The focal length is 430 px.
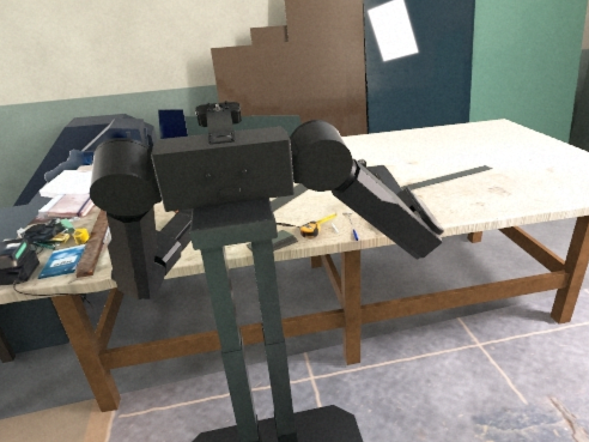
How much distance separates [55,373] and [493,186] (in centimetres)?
226.5

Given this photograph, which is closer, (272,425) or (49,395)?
(272,425)

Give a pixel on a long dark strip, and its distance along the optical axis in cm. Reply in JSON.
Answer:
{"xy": [480, 169], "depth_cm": 194.5}

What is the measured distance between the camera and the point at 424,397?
1831 millimetres

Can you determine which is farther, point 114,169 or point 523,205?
point 523,205

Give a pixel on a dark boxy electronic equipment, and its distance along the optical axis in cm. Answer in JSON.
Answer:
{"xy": [22, 265], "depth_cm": 137.2}

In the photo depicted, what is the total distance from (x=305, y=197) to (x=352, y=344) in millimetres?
735

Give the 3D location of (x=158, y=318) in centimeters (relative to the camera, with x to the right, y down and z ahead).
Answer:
(-78.2, 56.2, 248.2)

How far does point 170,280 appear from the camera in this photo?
9.239 ft

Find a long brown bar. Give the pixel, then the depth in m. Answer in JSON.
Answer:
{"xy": [96, 246], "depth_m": 1.537}

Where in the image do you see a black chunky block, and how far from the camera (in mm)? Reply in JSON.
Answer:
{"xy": [44, 232], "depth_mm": 1622}

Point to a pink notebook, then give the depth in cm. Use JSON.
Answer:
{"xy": [79, 205], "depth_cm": 186.2}

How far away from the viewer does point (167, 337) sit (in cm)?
232.9

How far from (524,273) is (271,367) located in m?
2.198

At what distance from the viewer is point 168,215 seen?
69.34 inches

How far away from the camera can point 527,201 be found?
1.626m

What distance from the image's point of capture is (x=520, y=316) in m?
2.232

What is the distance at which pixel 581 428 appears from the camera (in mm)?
1630

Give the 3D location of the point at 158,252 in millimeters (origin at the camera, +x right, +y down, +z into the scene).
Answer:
(-361, 84, 1154)

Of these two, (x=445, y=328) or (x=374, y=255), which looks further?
(x=374, y=255)

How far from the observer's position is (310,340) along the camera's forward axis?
2208 millimetres

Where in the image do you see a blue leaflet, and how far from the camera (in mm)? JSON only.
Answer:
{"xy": [68, 255], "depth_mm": 1501}

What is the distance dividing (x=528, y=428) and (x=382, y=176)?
1.251m
